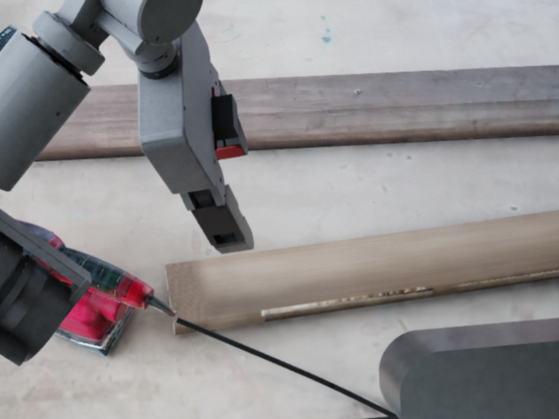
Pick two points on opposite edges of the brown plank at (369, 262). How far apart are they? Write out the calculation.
Real span ~ 9.9 cm
Opposite edges: (366, 236), (376, 305)
Span in the image = sqrt((376 - 366)**2 + (305 - 236)**2) = 70 px
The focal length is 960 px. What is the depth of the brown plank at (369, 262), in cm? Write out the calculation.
Distance = focal length * real span / span in the image = 960 * 9.9 / 70 = 135.8 cm
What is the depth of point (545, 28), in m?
1.574
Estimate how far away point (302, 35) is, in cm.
155.1
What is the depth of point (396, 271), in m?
1.282
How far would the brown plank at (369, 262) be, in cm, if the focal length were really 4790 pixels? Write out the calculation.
Distance = focal length * real span / span in the image = 4790 * 9.9 / 70 = 677.4 cm
